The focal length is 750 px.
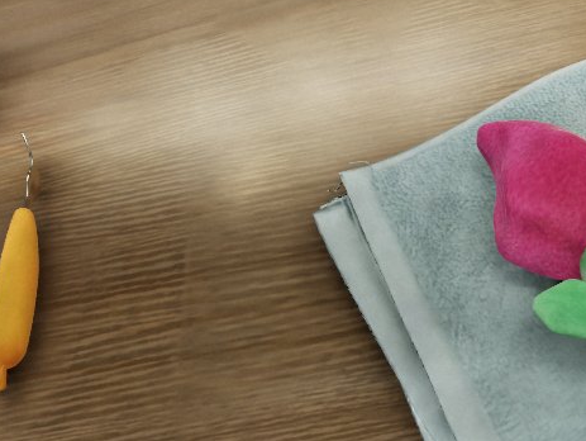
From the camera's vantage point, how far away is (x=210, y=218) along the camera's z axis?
0.393m

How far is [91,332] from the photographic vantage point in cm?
37.4

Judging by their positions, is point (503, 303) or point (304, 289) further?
point (304, 289)

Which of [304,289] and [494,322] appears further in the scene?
[304,289]

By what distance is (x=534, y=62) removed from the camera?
391mm

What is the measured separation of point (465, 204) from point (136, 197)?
0.593 feet

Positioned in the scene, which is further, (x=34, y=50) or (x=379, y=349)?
(x=34, y=50)

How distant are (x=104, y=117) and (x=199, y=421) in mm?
206

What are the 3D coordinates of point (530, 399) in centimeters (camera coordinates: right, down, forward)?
(8.8, 6.7, 27.2)

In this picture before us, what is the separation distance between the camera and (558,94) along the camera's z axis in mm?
344

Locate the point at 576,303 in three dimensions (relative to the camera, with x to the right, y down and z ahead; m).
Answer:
(0.093, 0.027, 0.242)

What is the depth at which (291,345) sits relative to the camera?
340mm

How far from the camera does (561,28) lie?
0.399 metres

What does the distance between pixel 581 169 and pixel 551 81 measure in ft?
0.313

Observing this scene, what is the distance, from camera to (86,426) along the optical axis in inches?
13.64

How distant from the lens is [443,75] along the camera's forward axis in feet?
1.322

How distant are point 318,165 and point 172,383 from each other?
0.434 ft
